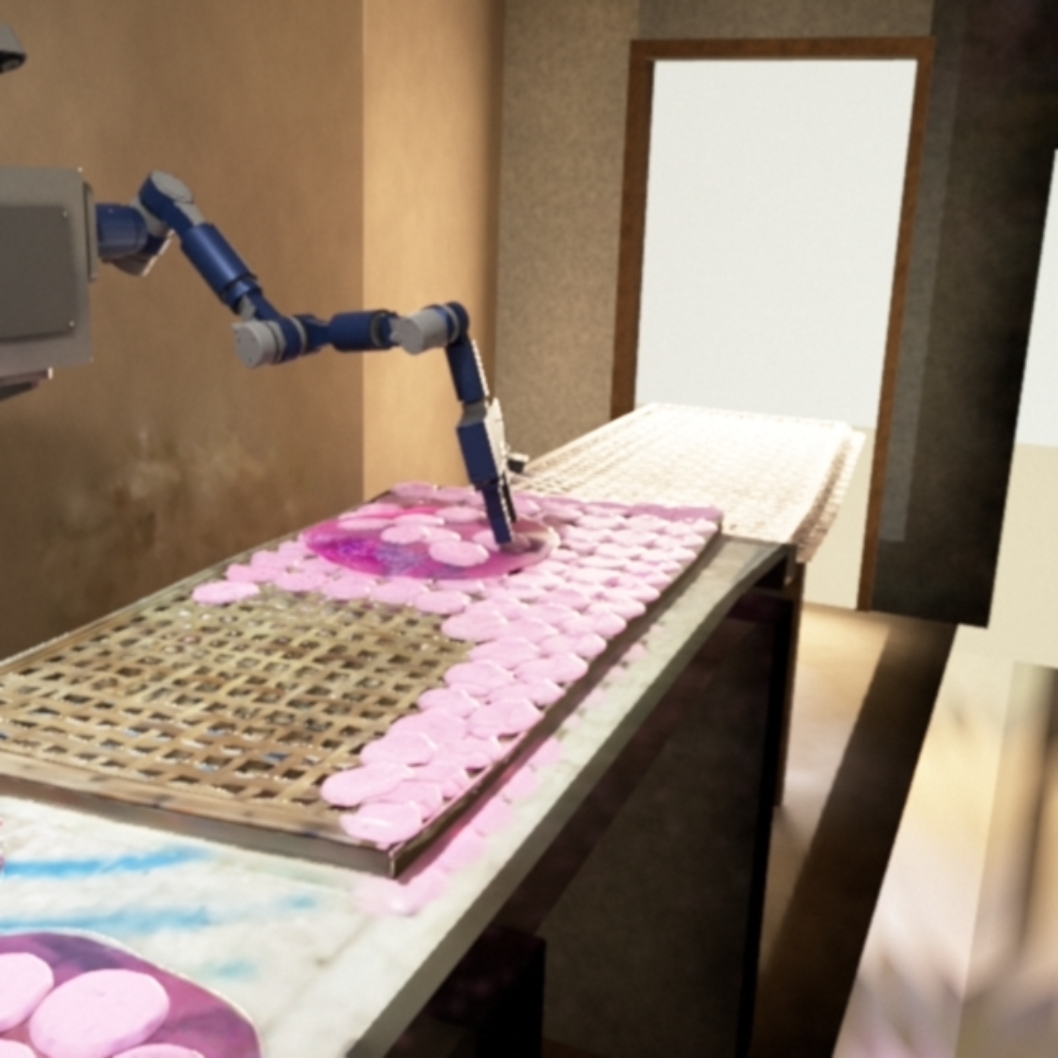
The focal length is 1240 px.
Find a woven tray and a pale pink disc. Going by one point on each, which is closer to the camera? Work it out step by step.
Woven tray: at (42, 784), depth ≈ 110.5 cm
Pale pink disc: at (106, 1014), depth ≈ 81.8 cm
Comparison: 81.8 < 110.5
Closer: pale pink disc
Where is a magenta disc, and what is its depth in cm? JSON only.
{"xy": [372, 557], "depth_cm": 173.9}
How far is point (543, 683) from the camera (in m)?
1.349
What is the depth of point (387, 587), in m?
1.652
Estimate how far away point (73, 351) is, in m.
1.727
